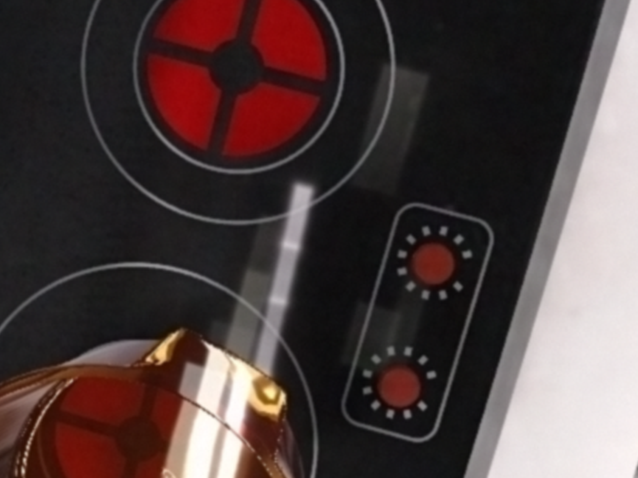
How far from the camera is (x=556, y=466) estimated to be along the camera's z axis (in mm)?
138

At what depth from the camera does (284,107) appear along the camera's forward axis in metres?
0.131

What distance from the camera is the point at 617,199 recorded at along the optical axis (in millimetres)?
138

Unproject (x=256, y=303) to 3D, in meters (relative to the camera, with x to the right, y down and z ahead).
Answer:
(-0.019, 0.019, 0.132)

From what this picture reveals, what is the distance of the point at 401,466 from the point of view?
5.24 inches

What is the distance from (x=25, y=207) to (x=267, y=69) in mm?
83

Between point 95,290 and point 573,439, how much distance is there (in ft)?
0.492

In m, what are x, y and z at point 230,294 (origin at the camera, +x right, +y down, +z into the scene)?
(-0.027, 0.016, 0.131)

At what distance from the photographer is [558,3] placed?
0.133 metres

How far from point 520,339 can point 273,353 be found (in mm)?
72

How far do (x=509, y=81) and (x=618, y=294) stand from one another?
0.230ft

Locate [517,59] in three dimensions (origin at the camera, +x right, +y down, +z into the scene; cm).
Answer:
(5.5, -5.1, 13.3)

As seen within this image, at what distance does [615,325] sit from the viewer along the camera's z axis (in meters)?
0.138

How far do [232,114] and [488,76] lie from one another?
7.4cm

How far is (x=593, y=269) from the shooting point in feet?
0.453

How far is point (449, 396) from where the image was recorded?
13.3 centimetres

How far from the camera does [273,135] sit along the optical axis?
0.131 m

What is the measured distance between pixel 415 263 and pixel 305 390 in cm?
4.9
